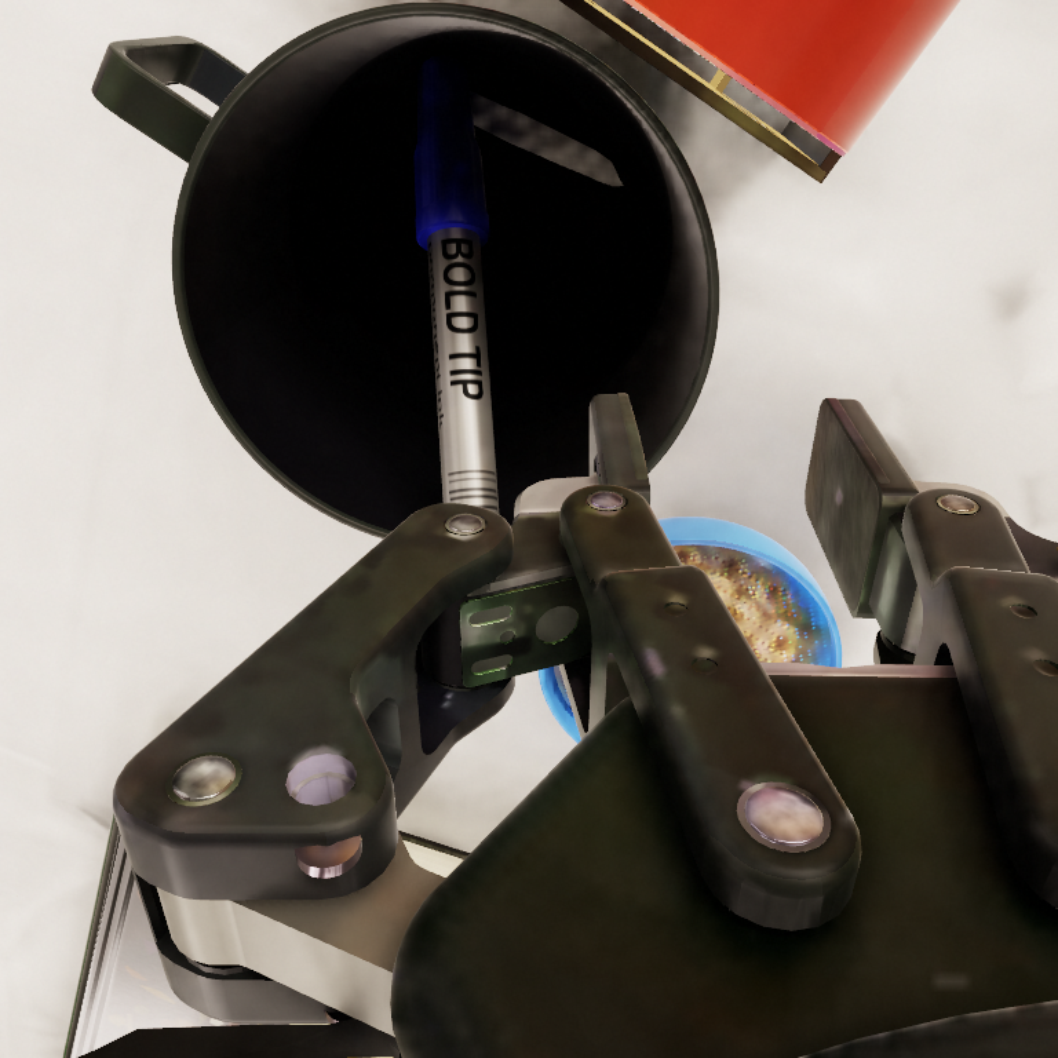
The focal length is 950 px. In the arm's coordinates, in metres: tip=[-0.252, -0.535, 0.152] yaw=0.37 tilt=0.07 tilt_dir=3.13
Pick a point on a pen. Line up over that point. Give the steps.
Pen: pixel (460, 241)
Spot straight below the gripper: (679, 289)
Offset right in the picture ≈ -0.057 m
Offset up in the picture ≈ 0.014 m
Picture right, in the arm's axes = (cos(yaw), sin(yaw)) = (cos(0.37), sin(0.37)) = (0.932, 0.362)
Picture up, in the arm's axes = (-sin(yaw), cos(yaw)) = (-0.362, 0.932)
Move = offset right × picture right + offset up × picture up = -0.057 × (0.932, 0.362) + 0.014 × (-0.362, 0.932) = (-0.058, -0.008) m
Goal = tip + move = (-0.252, -0.535) + (-0.058, -0.008) = (-0.310, -0.543) m
Length of the move = √((-0.058)² + (-0.008)²) = 0.059 m
Lined up already (within 0.02 m)? 0.059 ≥ 0.02, so no
